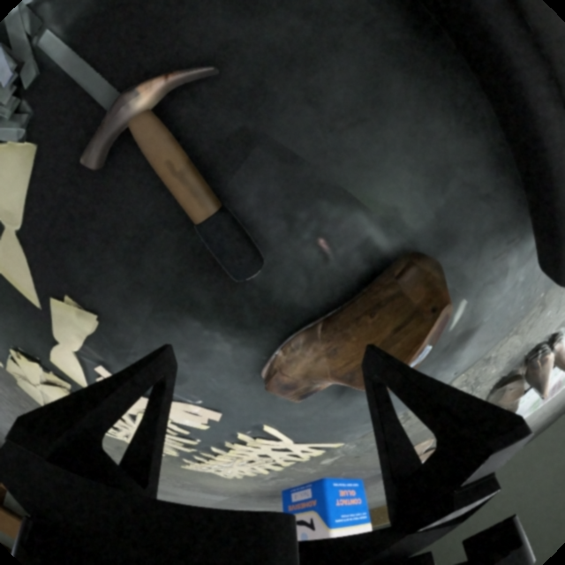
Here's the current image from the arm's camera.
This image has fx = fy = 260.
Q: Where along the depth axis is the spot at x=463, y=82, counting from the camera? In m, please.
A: 0.148 m.
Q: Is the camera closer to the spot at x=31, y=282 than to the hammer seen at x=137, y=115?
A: No.
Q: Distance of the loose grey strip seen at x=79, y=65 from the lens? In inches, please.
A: 4.7 in.
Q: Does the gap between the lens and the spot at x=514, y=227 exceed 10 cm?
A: Yes.
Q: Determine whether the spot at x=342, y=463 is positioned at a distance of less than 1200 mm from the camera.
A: Yes.
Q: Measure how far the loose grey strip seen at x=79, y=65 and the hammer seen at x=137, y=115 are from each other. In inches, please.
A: 3.6 in.
